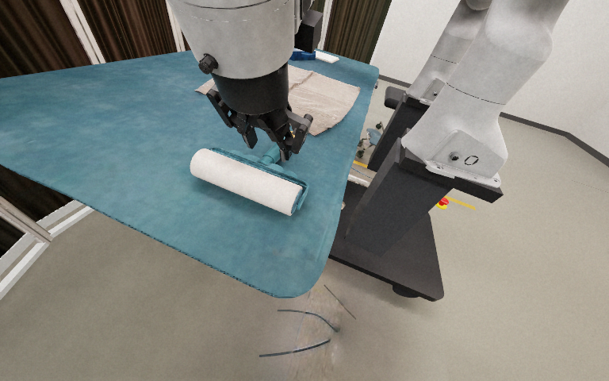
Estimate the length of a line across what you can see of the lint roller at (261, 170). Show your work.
True size ≈ 17.3 cm
Edge pixels: (209, 148), (308, 190)
Apparent size = √((308 - 209)² + (190 - 148)²) = 108 px
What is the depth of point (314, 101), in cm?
60.3
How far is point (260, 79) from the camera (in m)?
0.17
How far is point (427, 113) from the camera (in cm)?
42.1
